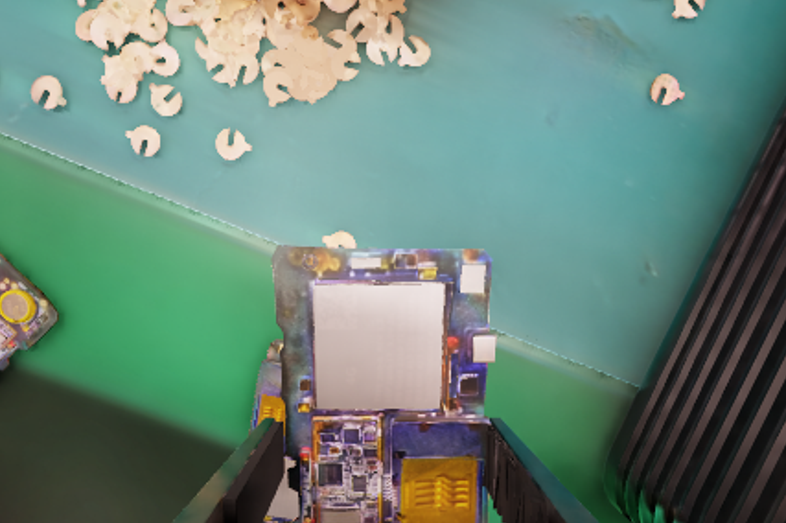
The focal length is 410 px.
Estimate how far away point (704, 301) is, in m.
0.25
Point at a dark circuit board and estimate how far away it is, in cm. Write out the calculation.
Pixel: (404, 450)
Opposite edges: (285, 429), (491, 422)
Span in the image = √((491 − 285)² + (429 − 422)²) = 206 px
Physical span ≈ 6.8 cm
Depth = focal length × physical span / span in the image = 410 × 6.8 / 206 = 13.5 cm
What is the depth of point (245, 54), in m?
0.24
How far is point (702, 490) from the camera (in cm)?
20.3
